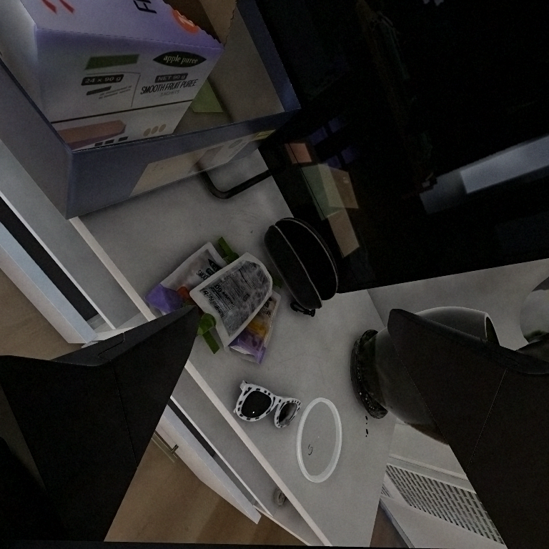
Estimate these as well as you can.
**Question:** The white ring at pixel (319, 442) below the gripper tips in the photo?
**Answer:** Yes.

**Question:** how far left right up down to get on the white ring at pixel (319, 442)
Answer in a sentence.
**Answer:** The offset is 6.3 centimetres right and 33.8 centimetres down.

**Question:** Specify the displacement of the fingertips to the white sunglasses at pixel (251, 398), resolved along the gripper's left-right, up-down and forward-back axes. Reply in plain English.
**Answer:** 3.9 centimetres left, 18.9 centimetres down and 13.8 centimetres forward in the hand's frame.

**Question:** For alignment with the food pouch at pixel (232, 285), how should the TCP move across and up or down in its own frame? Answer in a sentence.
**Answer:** The sideways and vertical offset from the gripper's axis to the food pouch at pixel (232, 285) is 6.2 centimetres left and 5.8 centimetres down.

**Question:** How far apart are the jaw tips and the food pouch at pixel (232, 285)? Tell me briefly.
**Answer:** Around 20.5 centimetres, I'd say.

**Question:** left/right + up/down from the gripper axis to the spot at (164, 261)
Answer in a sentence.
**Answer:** To line the gripper up with the spot at (164, 261) in its own frame, it should move 13.8 centimetres left and 2.4 centimetres down.

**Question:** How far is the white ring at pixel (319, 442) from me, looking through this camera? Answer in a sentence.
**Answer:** It's 40.6 centimetres away.

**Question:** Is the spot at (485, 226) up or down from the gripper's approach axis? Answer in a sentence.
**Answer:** In the gripper's frame, the vertical direction toward the spot at (485, 226) is up.

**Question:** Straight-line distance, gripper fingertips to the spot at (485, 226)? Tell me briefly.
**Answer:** Looks like 31.1 centimetres.

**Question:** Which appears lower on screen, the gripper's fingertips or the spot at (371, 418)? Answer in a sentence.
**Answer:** The spot at (371, 418) is lower in the photo.

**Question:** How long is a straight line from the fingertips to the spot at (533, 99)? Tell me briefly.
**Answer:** 31.1 centimetres, roughly.

